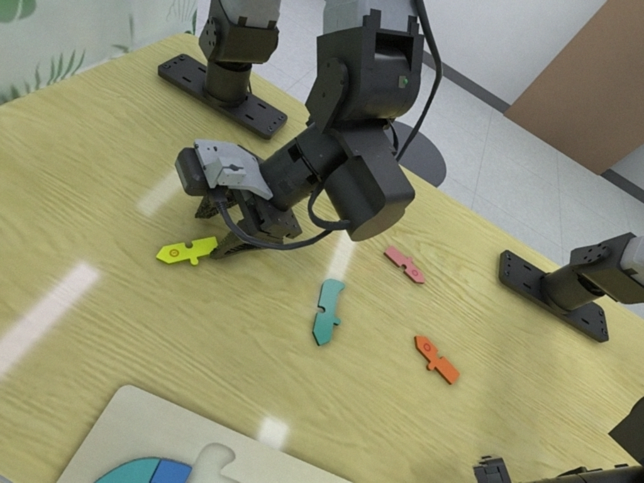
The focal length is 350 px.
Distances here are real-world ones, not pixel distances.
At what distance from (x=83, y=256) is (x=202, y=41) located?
31.6 cm

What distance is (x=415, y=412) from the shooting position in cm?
39.4

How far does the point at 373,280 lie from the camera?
47.5 centimetres

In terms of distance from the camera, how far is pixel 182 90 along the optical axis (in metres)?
0.545

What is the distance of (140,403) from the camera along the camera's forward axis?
304mm

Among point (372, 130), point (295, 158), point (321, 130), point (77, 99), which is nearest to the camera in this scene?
point (321, 130)

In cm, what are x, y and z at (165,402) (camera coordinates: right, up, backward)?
(-13.9, -14.2, -31.1)

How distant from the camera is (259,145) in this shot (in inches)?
21.22

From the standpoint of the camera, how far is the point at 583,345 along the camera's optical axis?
55.3 cm

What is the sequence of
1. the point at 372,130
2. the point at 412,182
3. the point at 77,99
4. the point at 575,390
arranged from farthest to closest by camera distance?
the point at 412,182 → the point at 575,390 → the point at 77,99 → the point at 372,130

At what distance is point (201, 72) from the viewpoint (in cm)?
55.9

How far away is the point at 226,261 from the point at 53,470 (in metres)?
0.229

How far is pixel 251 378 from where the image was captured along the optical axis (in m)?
0.353

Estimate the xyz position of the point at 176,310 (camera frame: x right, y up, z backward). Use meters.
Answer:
(-0.150, -0.071, -0.363)

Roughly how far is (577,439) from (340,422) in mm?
330

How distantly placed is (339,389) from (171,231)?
0.856 feet

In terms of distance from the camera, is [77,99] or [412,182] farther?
[412,182]

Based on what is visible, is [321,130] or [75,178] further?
[75,178]

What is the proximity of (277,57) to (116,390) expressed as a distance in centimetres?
214.5

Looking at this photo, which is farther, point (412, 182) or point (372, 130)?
point (412, 182)

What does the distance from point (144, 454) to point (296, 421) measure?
5.24 inches

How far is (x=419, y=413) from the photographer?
0.395m

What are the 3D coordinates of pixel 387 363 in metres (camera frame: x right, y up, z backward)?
(0.078, -0.144, -0.415)
